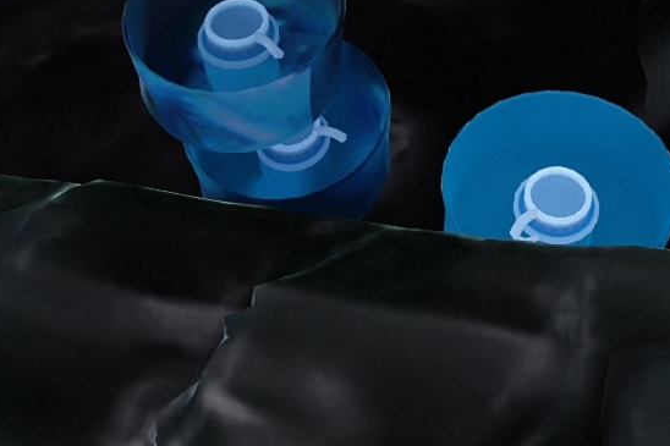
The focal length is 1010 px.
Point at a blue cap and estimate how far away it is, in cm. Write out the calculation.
Pixel: (215, 17)
Endpoints: (124, 41), (342, 41)
Apparent size = 342 − 124 = 218 px
True size ≈ 5.4 cm
Distance from the camera = focal length × true size / apparent size = 1010 × 5.4 / 218 = 25.0 cm
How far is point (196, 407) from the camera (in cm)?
14.6
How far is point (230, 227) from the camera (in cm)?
18.0
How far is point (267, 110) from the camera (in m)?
0.24
